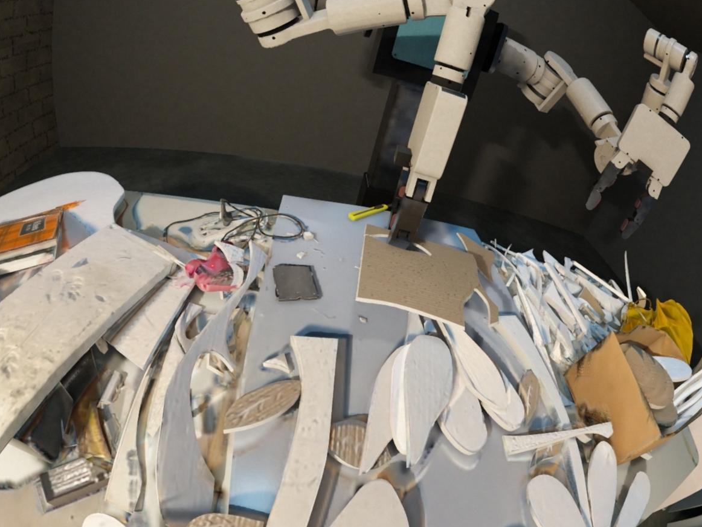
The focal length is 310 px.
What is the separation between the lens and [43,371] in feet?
0.704

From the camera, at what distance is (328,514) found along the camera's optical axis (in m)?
0.243

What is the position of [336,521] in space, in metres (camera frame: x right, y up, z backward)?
(-0.014, -0.235, -0.214)

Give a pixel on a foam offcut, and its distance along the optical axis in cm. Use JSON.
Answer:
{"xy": [181, 446], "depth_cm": 25.1}

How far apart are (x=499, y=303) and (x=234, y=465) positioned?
1.731ft

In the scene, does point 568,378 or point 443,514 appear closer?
point 443,514

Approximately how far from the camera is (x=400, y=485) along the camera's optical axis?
0.280 metres

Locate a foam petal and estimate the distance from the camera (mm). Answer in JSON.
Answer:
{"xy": [383, 436], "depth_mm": 302}

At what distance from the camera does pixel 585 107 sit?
60.3 centimetres

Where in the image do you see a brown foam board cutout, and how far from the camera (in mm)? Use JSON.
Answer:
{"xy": [386, 273], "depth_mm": 432}

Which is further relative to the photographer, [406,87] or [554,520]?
[406,87]

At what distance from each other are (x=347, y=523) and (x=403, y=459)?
112 mm

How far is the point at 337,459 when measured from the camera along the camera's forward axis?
28.7 cm

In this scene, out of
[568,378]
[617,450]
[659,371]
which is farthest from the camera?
[568,378]

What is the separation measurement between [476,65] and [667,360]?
861mm

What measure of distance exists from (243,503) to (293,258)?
380 mm

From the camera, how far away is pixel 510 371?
43.5 centimetres

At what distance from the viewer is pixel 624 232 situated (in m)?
0.528

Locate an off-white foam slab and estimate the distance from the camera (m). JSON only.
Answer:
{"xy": [117, 260], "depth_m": 0.395}

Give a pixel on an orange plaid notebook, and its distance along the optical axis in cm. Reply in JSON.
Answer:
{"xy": [14, 240], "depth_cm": 30.1}

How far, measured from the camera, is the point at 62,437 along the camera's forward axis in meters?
0.220

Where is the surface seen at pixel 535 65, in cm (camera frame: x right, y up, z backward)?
(53.9, 58.1, -66.6)
